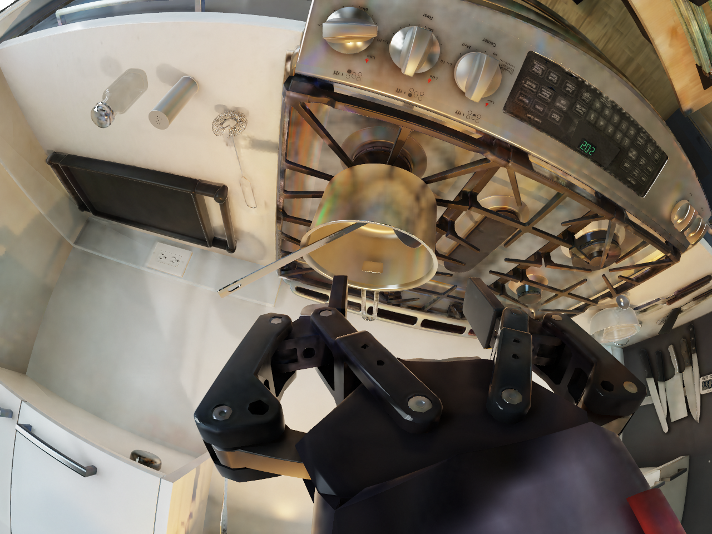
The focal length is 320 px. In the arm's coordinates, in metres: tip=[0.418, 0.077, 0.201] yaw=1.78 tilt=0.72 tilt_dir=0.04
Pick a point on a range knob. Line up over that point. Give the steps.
Range knob: pixel (342, 36)
Where the gripper would land: (418, 74)
Error right in the image ≈ -0.075 m
Error up in the image ≈ 0.046 m
Image right, in the arm's axes = (cos(yaw), sin(yaw)) = (cos(1.78), sin(1.78)) = (-0.208, 0.978)
Image up, in the arm's axes = (-sin(yaw), cos(yaw)) = (-0.978, -0.208)
Move = error right × image right + error up × image up = -0.075 × (-0.208, 0.978) + 0.046 × (-0.978, -0.208) = (-0.029, -0.083) m
New position = tip + move = (0.418, 0.077) + (-0.029, -0.083) = (0.389, -0.006) m
Length of the move = √((-0.029)² + (-0.083)²) = 0.088 m
Lined up before the move (within 0.02 m)? 0.088 ≥ 0.02, so no
